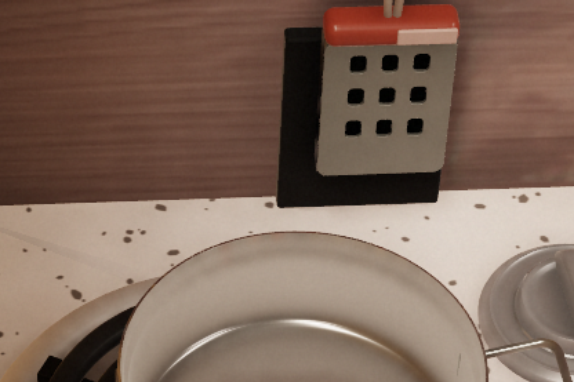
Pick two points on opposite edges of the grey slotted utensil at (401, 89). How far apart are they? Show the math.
Real size ≈ 3.7 cm
Edges: (319, 84), (452, 93)
Apparent size = sqrt((452 - 319)^2 + (93 - 84)^2) = 133 px
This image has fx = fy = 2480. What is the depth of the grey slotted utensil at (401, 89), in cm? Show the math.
Depth = focal length * real size / apparent size = 2480 * 3.7 / 133 = 69.0 cm
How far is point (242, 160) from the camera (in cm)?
71.8
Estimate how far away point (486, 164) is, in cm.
72.9
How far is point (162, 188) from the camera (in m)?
0.724
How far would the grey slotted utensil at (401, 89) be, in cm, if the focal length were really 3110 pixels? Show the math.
Depth = focal length * real size / apparent size = 3110 * 3.7 / 133 = 86.5 cm
